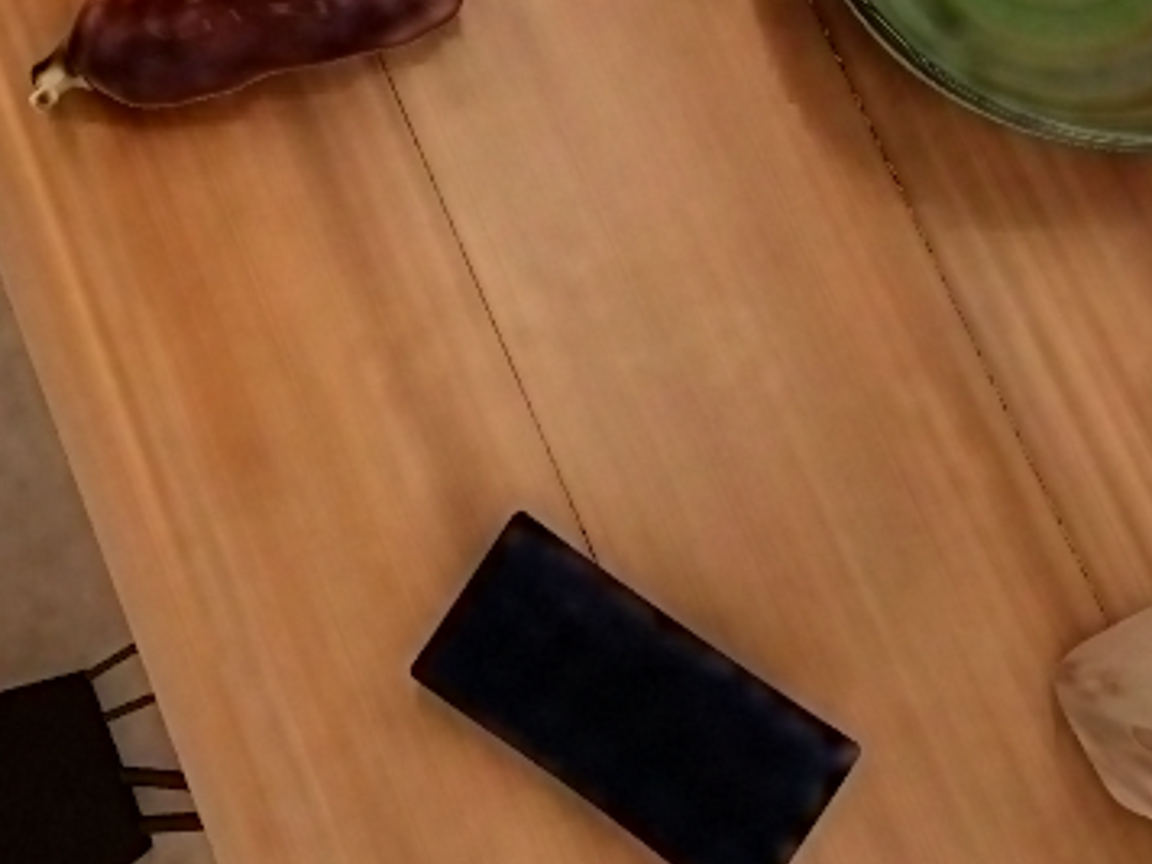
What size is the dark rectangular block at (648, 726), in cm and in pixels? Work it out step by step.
True span ≈ 12.5 cm
Edge pixels: (459, 595), (805, 836)
Span in the image = √((805 - 459)² + (836 - 595)²) = 422 px
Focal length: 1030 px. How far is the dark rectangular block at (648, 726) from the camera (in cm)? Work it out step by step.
Distance = focal length × true span / span in the image = 1030 × 12.5 / 422 = 30.5 cm
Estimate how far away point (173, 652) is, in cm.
33.7
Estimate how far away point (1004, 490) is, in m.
0.346
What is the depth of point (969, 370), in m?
0.351
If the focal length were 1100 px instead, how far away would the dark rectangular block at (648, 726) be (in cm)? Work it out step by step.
Distance = focal length × true span / span in the image = 1100 × 12.5 / 422 = 32.6 cm
